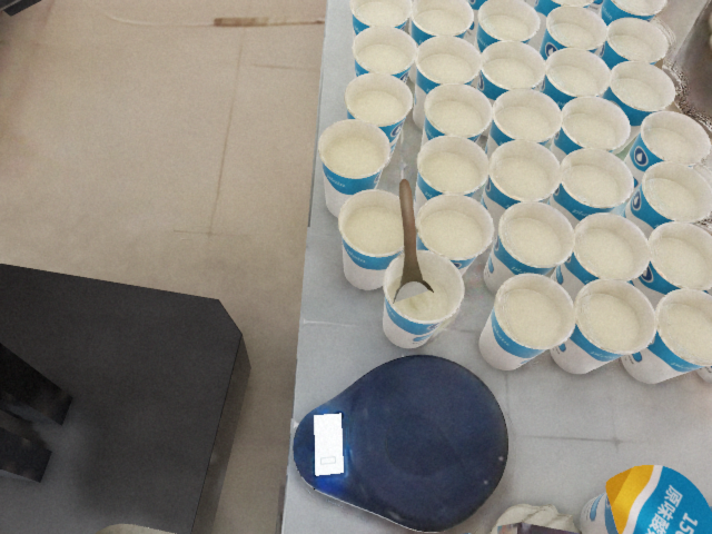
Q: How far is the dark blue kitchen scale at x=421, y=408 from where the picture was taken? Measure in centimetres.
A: About 50.9 cm.
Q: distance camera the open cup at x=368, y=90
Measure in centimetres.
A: The camera is 62.3 cm from the open cup at x=368, y=90.
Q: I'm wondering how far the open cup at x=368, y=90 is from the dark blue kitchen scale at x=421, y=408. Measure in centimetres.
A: ~33.5 cm
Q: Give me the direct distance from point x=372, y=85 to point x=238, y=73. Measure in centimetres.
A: The distance is about 125.0 cm.
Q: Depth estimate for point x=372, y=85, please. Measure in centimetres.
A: Close to 61.9 cm.
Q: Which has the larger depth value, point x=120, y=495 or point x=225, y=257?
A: Point x=225, y=257 is more distant.
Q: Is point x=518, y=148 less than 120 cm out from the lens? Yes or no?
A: yes
